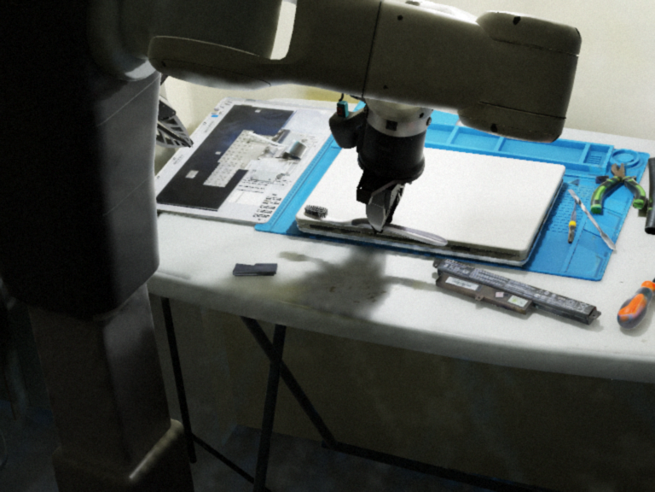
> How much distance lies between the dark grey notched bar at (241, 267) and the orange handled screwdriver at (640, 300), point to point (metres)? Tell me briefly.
It's about 0.50 meters.
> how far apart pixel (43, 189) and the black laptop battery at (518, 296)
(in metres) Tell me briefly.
Straight line: 0.61 meters.
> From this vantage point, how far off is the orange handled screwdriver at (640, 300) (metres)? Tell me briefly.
Around 1.82 meters.
